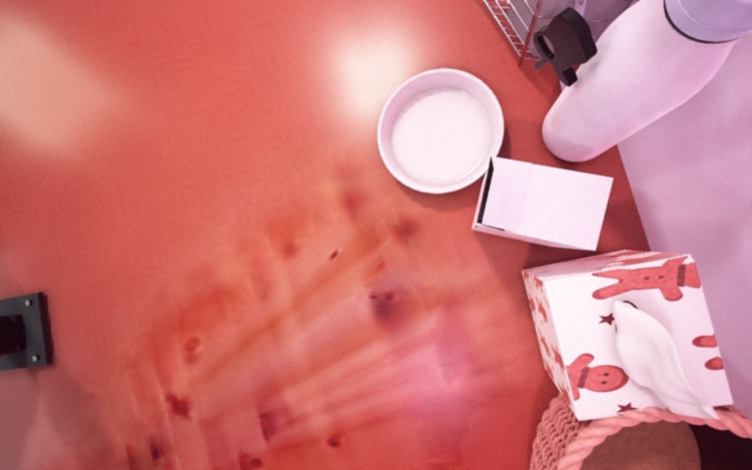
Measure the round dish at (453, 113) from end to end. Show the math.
Actual size ≈ 13.9 cm
Endpoints: (377, 130), (503, 130)
Size in the image = 503 − 377 = 126 px
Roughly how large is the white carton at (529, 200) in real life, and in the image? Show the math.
Actual size ≈ 9.1 cm
Endpoints: (481, 190), (603, 216)
Size in the image = √((603 − 481)² + (216 − 190)²) = 125 px
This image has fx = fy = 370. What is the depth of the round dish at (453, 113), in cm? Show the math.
Distance = focal length × actual size / size in the image = 370 × 13.9 / 126 = 40.8 cm
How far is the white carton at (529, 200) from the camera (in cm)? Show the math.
Distance = focal length × actual size / size in the image = 370 × 9.1 / 125 = 26.9 cm
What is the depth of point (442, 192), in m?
0.41
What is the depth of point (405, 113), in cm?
45.0
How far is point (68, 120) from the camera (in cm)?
57.4
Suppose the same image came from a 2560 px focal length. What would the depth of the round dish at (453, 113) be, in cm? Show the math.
Distance = focal length × actual size / size in the image = 2560 × 13.9 / 126 = 282.4 cm
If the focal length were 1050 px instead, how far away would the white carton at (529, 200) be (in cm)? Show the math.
Distance = focal length × actual size / size in the image = 1050 × 9.1 / 125 = 76.4 cm
